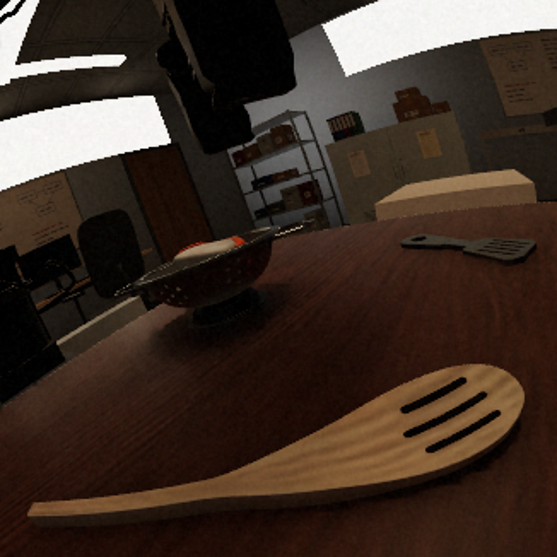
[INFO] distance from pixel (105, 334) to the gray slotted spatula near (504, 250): 51.9 cm
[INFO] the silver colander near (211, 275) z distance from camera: 16.1 cm
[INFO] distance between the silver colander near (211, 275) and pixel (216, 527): 12.1 cm
